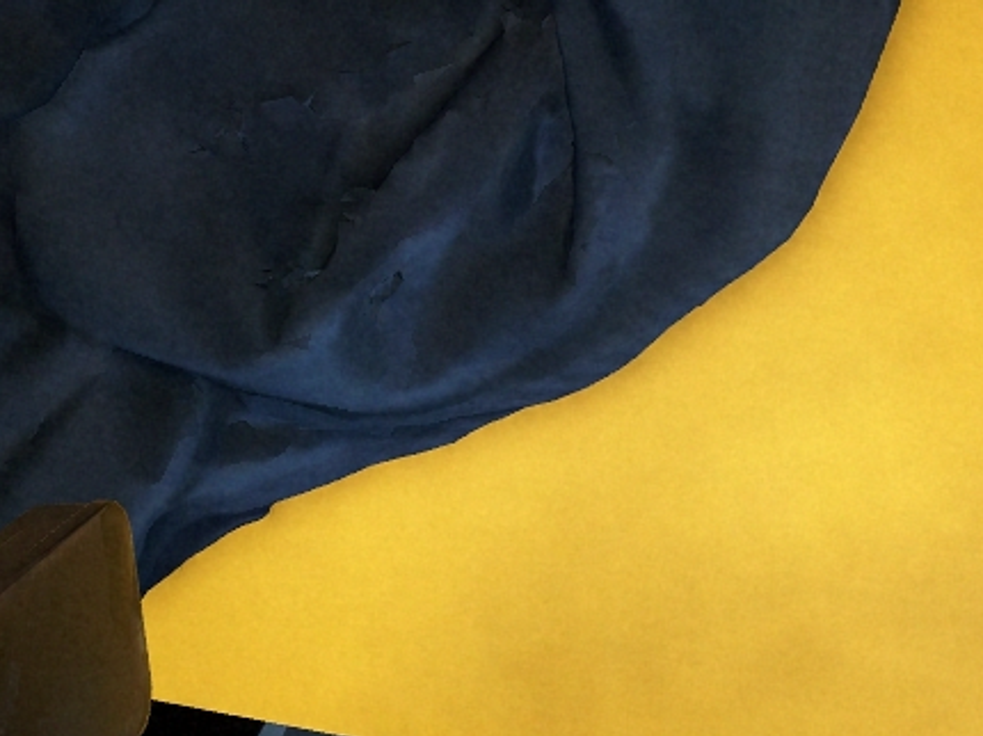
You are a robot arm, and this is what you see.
gap between jaw tips and the spot at pixel column 101, row 179?

approximately 9.5 inches

State whether the spot at pixel column 152, row 56 appears left or right of the gripper.

left

Should the gripper go up or down in the onboard camera view so it's aimed squarely at the spot at pixel column 152, row 56?

up

Find the depth of the spot at pixel column 152, row 56.

approximately 12.7 inches

